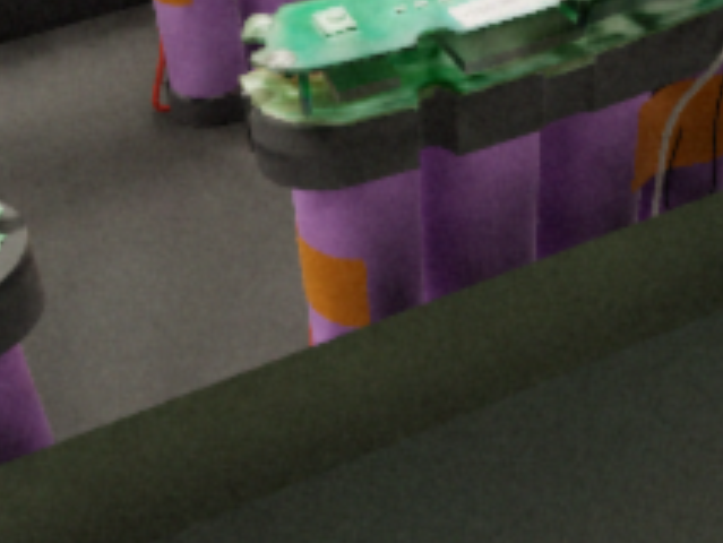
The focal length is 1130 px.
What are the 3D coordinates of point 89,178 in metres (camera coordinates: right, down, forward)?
(-0.072, -0.025, 0.295)

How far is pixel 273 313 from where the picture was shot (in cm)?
25.4

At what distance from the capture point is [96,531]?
101mm

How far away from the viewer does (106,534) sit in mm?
101

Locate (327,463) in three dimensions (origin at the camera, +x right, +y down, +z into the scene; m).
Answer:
(-0.003, 0.017, 0.105)

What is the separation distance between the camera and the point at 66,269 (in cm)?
26.9

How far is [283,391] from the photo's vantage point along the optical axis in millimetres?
111

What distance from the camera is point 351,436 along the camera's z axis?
10.7 centimetres

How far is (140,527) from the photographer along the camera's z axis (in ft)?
0.332

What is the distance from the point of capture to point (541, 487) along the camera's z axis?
121 mm

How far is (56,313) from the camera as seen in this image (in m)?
0.258

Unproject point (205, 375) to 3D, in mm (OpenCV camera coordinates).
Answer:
(-33, 21, 242)
